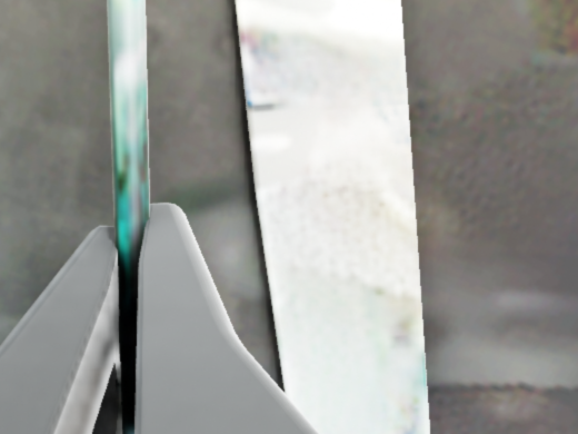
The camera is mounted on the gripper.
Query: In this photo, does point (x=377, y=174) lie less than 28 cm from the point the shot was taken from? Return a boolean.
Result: true
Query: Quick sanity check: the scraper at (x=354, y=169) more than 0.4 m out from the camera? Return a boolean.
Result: false
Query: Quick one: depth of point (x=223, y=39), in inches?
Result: 6.2 in
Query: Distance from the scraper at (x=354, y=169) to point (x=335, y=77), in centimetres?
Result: 1.4 cm
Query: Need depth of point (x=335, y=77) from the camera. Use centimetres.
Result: 15.9 cm
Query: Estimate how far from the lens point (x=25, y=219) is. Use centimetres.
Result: 16.6 cm
